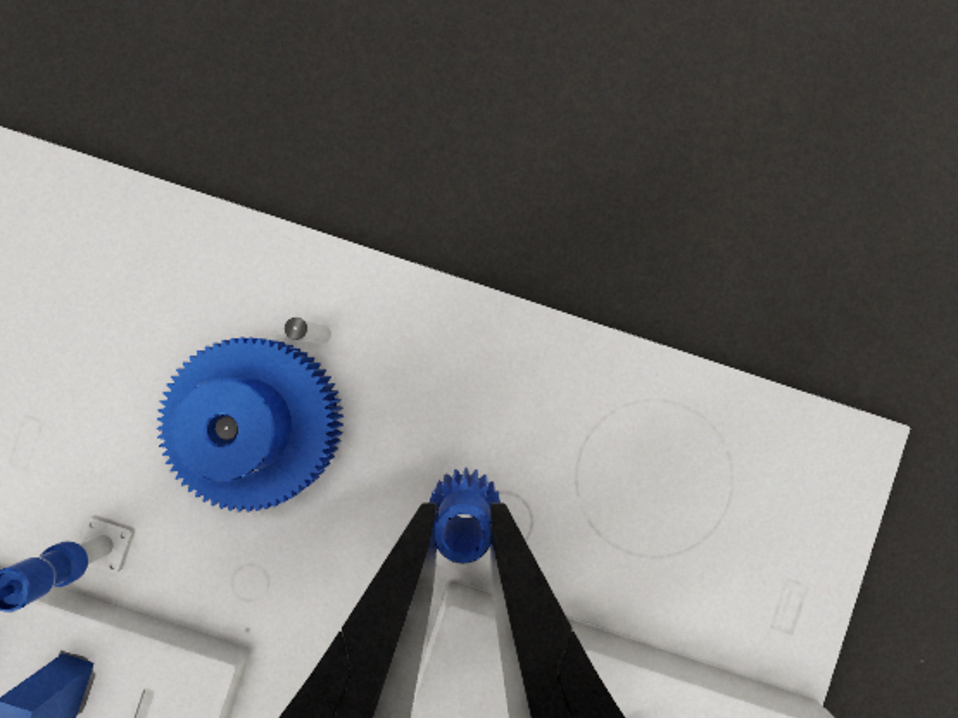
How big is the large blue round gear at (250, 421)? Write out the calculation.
Physical span ≈ 6.3 cm
Opposite edges: (250, 336), (250, 512)
Span in the image = 512 - 336 = 176 px
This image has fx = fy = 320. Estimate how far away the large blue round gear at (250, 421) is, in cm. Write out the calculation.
Depth = focal length * physical span / span in the image = 320 * 6.3 / 176 = 11.5 cm
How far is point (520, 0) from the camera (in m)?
0.134
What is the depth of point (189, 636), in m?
0.121
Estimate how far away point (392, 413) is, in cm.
12.6
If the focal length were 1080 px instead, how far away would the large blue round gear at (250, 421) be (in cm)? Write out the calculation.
Depth = focal length * physical span / span in the image = 1080 * 6.3 / 176 = 38.7 cm
